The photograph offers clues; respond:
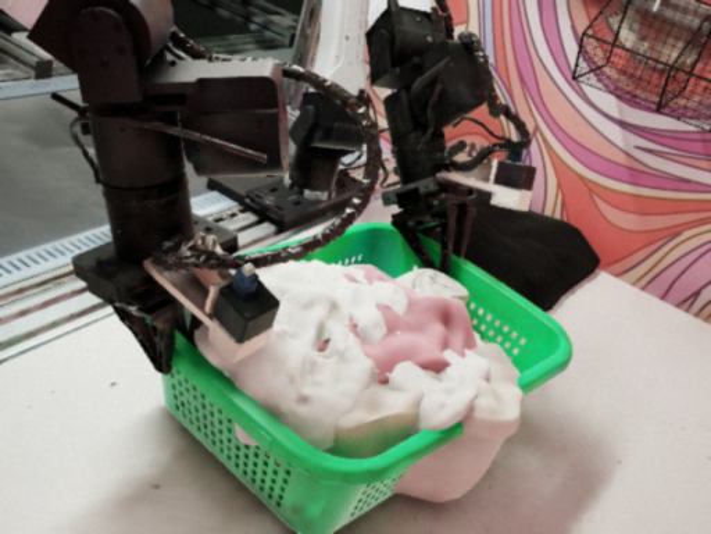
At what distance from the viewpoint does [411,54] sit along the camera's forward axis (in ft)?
2.929

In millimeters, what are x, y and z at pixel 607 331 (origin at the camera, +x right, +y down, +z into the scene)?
(318, 81, 1066)

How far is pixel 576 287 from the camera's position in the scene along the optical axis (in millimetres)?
1155

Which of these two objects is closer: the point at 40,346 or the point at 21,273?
the point at 40,346

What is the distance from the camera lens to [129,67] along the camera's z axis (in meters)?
0.499

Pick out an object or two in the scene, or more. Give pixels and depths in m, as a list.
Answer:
- green plastic basket (314, 494): 0.599 m
- black wire basket (658, 106): 1.035 m

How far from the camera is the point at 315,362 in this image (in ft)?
2.057

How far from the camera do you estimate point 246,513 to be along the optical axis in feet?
2.109

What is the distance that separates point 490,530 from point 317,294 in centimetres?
24.4

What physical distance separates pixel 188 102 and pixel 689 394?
0.718 m

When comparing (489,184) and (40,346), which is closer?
(40,346)

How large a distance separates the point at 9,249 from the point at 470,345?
0.484 metres

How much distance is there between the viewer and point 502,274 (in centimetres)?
108.2

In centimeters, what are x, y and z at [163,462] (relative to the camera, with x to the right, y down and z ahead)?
(-15.1, 15.3, 66.5)

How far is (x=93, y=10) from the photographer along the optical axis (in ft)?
1.586

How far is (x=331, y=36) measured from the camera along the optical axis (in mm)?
1041

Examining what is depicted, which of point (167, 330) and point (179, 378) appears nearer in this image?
point (167, 330)

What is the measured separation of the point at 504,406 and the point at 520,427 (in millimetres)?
195
